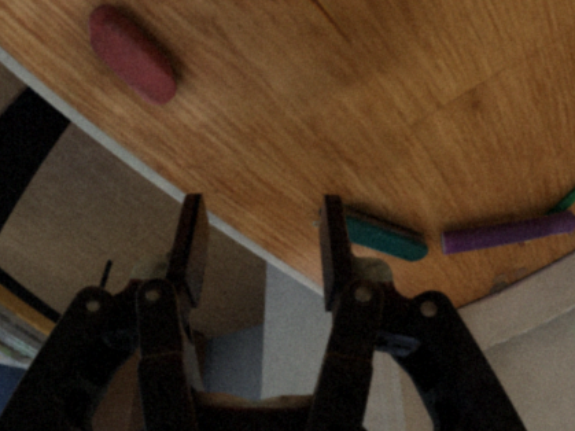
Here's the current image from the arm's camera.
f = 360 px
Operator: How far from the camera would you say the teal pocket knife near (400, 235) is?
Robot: 9.5 inches
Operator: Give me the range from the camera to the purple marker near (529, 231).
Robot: 9.1 inches
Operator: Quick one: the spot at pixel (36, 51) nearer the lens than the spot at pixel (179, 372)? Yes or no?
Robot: No
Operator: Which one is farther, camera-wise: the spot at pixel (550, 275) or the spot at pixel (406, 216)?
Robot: The spot at pixel (550, 275)
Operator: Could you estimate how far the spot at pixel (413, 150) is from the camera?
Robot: 8.0 inches
